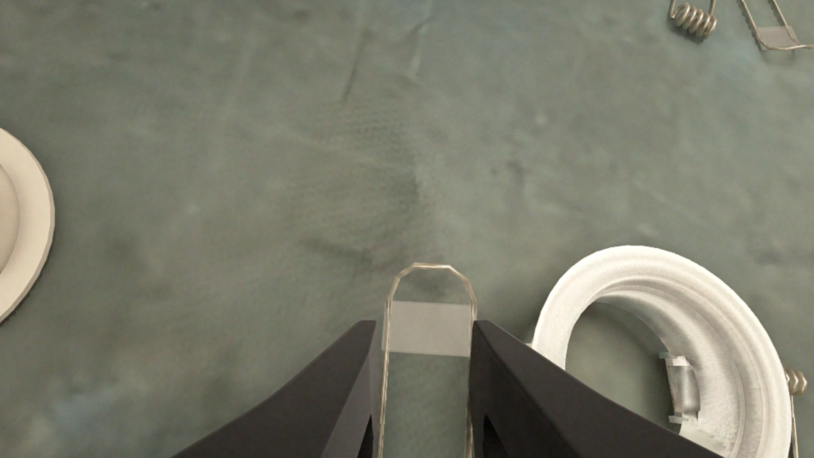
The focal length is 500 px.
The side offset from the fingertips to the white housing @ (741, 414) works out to 7 centimetres to the right.
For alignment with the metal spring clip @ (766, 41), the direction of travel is right.
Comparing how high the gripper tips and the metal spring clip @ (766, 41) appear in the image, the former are lower.
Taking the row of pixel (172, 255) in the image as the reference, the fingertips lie below it.
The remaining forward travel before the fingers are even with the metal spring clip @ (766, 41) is 13 centimetres.
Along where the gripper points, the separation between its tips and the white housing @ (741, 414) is 2 centimetres.
